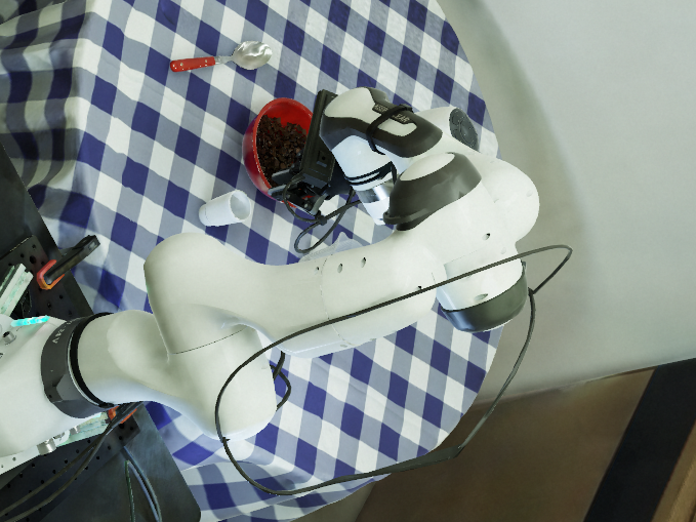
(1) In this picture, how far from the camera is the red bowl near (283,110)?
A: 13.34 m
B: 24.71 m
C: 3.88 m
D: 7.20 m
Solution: C: 3.88 m
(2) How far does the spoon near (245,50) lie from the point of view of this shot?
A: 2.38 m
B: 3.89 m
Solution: B: 3.89 m
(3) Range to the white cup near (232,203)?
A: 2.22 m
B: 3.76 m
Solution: B: 3.76 m
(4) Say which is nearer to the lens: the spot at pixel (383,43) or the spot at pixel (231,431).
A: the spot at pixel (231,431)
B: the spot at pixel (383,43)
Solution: A: the spot at pixel (231,431)
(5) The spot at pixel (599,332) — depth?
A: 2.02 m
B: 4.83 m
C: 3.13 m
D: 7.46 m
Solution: B: 4.83 m
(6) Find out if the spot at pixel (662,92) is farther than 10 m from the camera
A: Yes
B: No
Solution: B: No
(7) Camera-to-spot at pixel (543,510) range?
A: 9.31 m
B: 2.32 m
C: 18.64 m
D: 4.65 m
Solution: D: 4.65 m
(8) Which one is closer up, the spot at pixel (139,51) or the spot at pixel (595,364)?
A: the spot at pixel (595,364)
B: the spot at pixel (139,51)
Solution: B: the spot at pixel (139,51)
